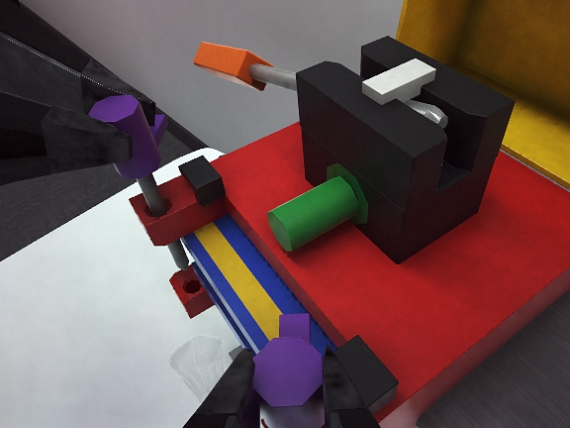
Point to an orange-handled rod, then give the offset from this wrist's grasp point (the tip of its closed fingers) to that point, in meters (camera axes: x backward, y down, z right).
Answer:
(248, 72), offset (-0.133, -0.113, -0.021)

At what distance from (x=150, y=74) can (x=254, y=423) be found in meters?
1.69

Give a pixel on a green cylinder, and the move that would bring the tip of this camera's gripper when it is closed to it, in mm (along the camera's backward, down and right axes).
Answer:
(331, 212), offset (-46, -36, 15)

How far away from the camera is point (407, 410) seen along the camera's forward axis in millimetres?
136

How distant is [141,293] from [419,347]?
1.133 feet

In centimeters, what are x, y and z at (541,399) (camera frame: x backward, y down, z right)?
(-15.2, 6.6, 9.1)

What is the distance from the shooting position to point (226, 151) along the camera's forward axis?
1.46m

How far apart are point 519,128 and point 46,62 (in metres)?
0.20

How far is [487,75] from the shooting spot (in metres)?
0.25

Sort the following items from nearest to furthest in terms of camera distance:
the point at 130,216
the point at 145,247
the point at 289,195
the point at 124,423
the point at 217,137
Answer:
the point at 289,195
the point at 124,423
the point at 145,247
the point at 130,216
the point at 217,137

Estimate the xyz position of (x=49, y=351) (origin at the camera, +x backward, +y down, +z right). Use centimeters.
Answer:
(-39.8, 12.0, -20.5)

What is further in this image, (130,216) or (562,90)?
(130,216)

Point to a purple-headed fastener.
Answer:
(112, 111)

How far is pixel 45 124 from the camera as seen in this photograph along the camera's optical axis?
13.9 centimetres

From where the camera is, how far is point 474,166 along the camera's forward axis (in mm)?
146

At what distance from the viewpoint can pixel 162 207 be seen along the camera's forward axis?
0.19m

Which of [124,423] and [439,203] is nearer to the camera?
[439,203]

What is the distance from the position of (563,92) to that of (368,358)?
0.588 feet

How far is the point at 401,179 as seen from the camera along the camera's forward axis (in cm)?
13.2

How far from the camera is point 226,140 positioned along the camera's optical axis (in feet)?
4.63
